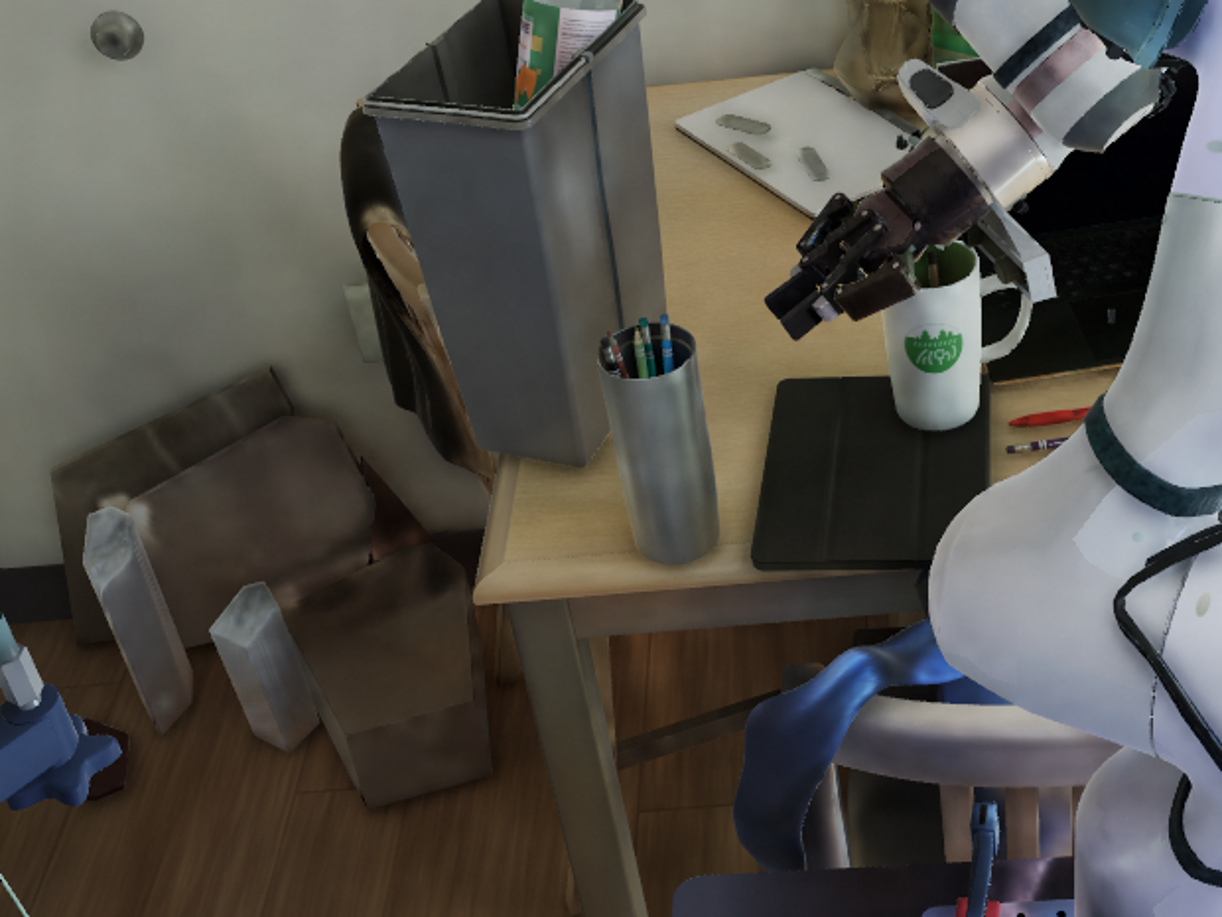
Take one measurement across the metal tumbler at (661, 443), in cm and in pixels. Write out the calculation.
Physical size: about 7.6 cm
Endpoints: (615, 453), (709, 434)
Apparent size = sqrt((709 - 615)^2 + (453 - 434)^2) = 96 px
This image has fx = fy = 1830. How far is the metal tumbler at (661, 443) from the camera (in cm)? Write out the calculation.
Distance from the camera = focal length * physical size / apparent size = 1830 * 7.6 / 96 = 144.9 cm
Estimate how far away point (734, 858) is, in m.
2.234
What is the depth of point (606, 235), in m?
1.588
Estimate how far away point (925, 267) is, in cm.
158.5
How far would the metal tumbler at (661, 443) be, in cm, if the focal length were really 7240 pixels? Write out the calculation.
Distance from the camera = focal length * physical size / apparent size = 7240 * 7.6 / 96 = 573.2 cm
